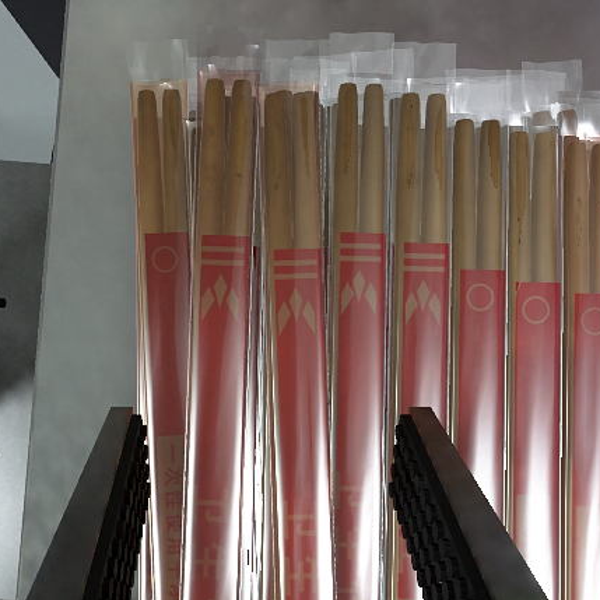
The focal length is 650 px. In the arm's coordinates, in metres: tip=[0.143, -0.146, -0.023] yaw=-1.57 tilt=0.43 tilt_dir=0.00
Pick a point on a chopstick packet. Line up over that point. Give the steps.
Chopstick packet: pixel (582, 420)
Going straight down, the gripper lands at: (266, 436)
Gap right in the image ≈ 0.073 m
Gap up in the image ≈ 0.004 m
Image right, in the arm's axes = (cos(yaw), sin(yaw)) = (cos(-1.57), sin(-1.57)) = (0.001, -1.000)
Image up, in the arm's axes = (-sin(yaw), cos(yaw)) = (1.000, 0.001)
Move = gap right × image right + gap up × image up = 0.073 × (0.001, -1.000) + 0.004 × (1.000, 0.001) = (0.004, -0.073) m
Target = tip + move = (0.143, -0.146) + (0.004, -0.073) = (0.147, -0.219) m
Distance to move = √(0.004² + (-0.073)²) = 0.073 m
Lined up to begin with (within 0.02 m)? 0.073 ≥ 0.02, so no
